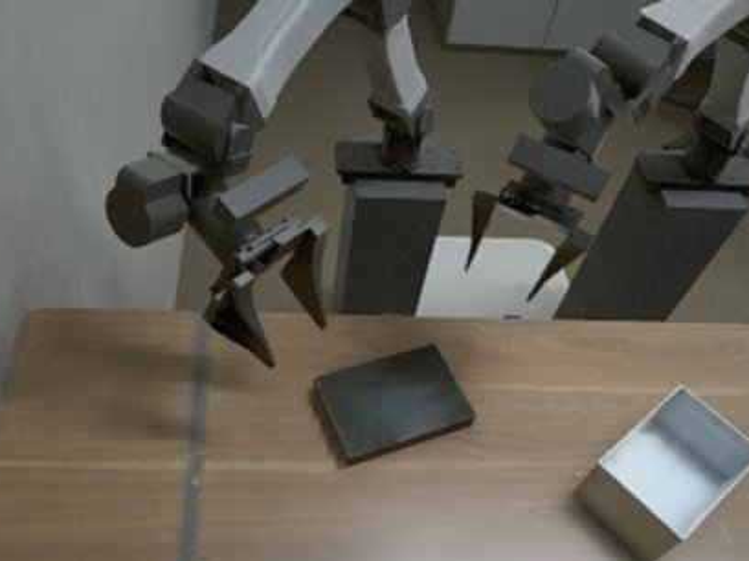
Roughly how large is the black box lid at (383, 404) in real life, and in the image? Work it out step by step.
True size ≈ 16.6 cm
Edge pixels: (328, 423), (454, 381)
Size in pixels = √((454 − 328)² + (423 − 381)²) = 133 px
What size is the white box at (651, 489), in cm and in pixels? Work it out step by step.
True size ≈ 18.0 cm
Edge pixels: (613, 529), (721, 417)
Size in pixels = √((721 − 613)² + (529 − 417)²) = 156 px
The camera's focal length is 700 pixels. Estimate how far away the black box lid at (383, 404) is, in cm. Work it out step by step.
Distance from the camera = focal length × true size ÷ size in pixels = 700 × 16.6 ÷ 133 = 87.4 cm
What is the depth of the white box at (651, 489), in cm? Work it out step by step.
Distance from the camera = focal length × true size ÷ size in pixels = 700 × 18.0 ÷ 156 = 80.8 cm
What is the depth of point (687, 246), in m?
1.20
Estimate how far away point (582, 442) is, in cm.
85.1
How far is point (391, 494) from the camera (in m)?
0.79
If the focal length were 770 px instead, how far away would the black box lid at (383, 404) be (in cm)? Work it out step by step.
Distance from the camera = focal length × true size ÷ size in pixels = 770 × 16.6 ÷ 133 = 96.1 cm
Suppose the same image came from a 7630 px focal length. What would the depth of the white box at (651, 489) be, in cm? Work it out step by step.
Distance from the camera = focal length × true size ÷ size in pixels = 7630 × 18.0 ÷ 156 = 880.4 cm
